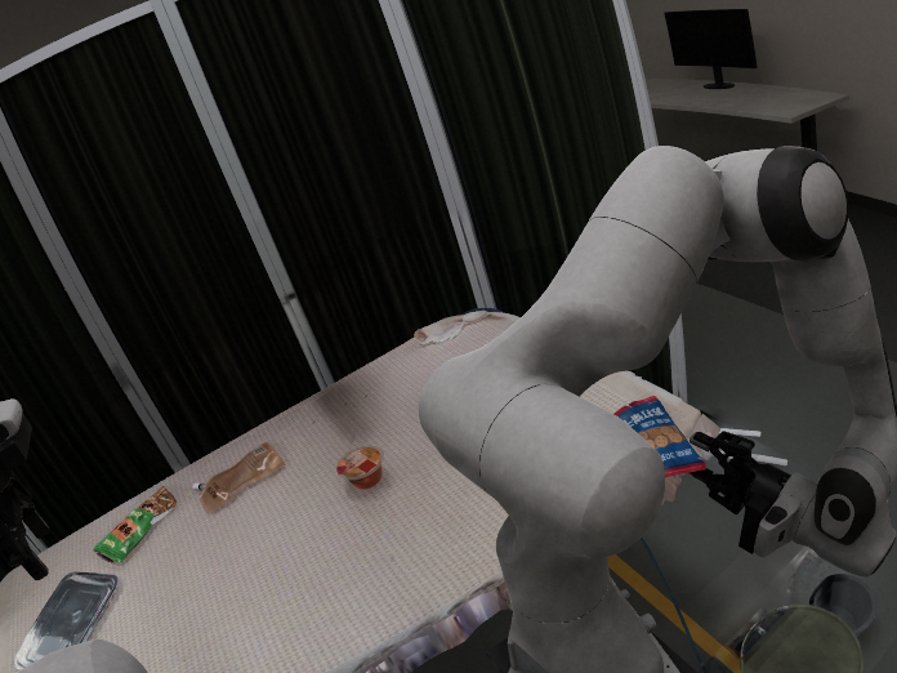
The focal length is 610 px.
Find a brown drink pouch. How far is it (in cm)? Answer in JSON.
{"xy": [263, 454], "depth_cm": 121.6}
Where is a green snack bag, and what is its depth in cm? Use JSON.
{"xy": [160, 499], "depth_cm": 121.8}
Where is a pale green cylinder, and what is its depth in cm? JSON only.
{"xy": [802, 665], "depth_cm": 100.0}
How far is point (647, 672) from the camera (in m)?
0.57
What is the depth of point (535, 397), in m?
0.47
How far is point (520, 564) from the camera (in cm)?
52.4
